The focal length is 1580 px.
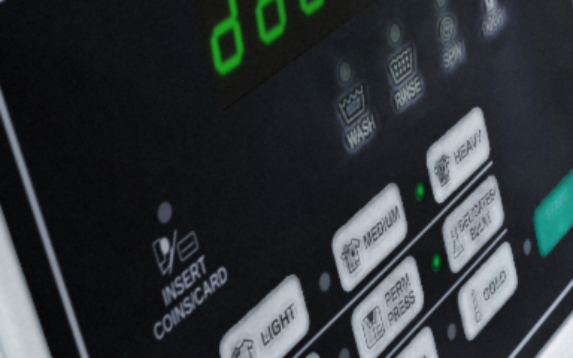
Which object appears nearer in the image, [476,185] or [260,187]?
[260,187]

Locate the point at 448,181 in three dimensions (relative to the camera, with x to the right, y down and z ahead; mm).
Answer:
(31, 0, 307)

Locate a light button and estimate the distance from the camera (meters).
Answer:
(245, 354), 0.257 meters

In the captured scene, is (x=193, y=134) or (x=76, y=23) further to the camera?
(x=193, y=134)

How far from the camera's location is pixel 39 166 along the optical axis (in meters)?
0.218

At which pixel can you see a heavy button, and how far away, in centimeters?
(466,148), 31.2 centimeters

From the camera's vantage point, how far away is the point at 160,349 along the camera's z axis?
24.0 centimetres

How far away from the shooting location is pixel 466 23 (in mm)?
311

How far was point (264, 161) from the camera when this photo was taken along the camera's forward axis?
25.9cm

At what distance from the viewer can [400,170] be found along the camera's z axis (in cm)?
29.3

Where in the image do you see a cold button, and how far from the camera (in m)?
(493,273), 0.323 m

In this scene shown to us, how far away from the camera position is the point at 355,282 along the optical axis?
28.2 cm

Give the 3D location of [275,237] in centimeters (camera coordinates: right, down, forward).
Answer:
(-0.2, 1.0, 26.2)

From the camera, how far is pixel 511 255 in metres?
0.329

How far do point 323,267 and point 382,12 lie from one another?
0.159 feet

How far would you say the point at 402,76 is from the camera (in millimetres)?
292

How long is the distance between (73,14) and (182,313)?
51 mm

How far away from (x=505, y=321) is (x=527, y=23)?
0.063 m

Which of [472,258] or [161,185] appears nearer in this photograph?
[161,185]

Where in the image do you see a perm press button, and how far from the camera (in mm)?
[388,297], 291 mm

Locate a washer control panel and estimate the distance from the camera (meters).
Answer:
(525, 26), 0.331 meters

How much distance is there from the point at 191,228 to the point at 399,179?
0.197 ft
